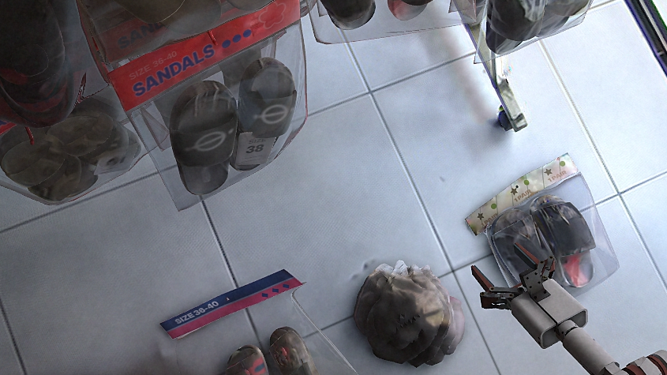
<question>Compute the depth of the brown cloth located at (413, 309) in camera coordinates. Answer in meters. Number only.</question>
<answer>1.30</answer>
<question>what depth is point (629, 304) at
Answer in meters. Number only.</question>
<answer>1.46</answer>
<question>Please tell me the depth of point (571, 123) as seen from the camera. Answer in meters. Number only.</question>
<answer>1.54</answer>
